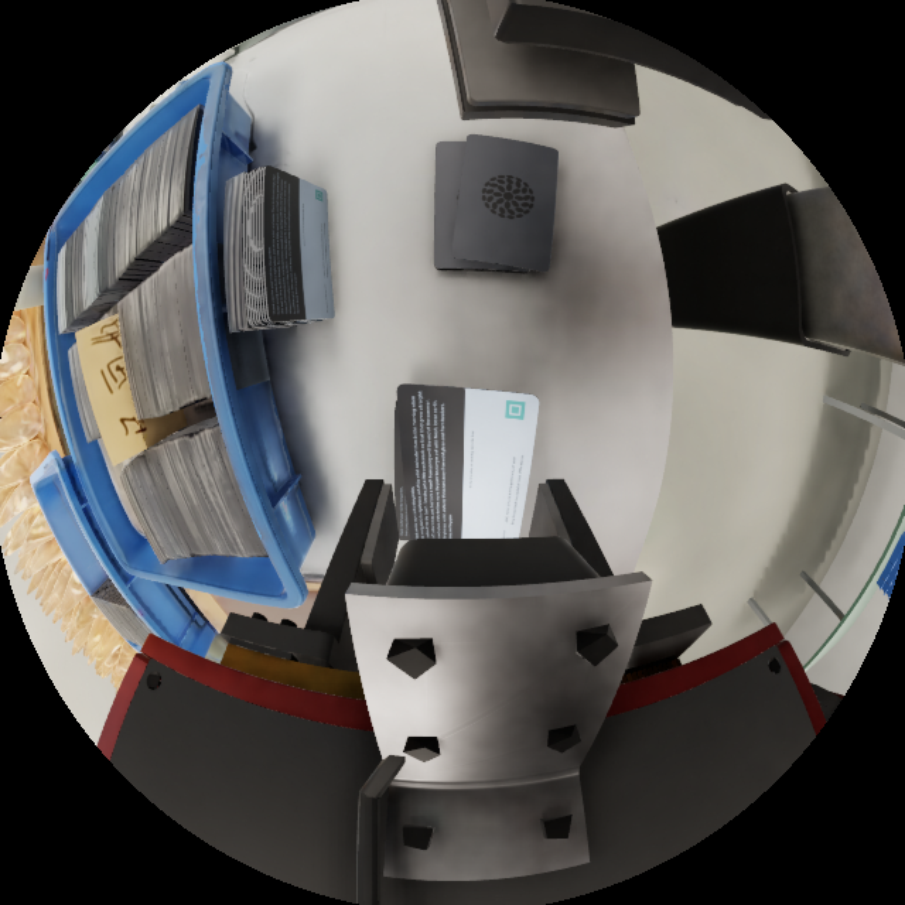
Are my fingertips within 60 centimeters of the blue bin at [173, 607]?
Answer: yes
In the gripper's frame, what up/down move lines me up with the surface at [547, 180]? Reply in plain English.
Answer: It's 15 centimeters up in the gripper's frame.
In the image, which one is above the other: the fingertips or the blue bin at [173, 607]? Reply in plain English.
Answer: In the image, the fingertips are above the blue bin at [173, 607].
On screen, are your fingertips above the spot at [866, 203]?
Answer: No.
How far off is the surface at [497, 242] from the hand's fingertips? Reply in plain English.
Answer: About 14 centimeters.
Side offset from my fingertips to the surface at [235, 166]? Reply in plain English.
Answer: About 14 centimeters to the left.
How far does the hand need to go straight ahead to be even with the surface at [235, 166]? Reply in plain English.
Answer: Looks like 9 centimeters.
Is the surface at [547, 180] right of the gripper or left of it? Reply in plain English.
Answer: Easy: right.
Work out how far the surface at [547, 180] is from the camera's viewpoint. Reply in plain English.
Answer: 13 centimeters, roughly.
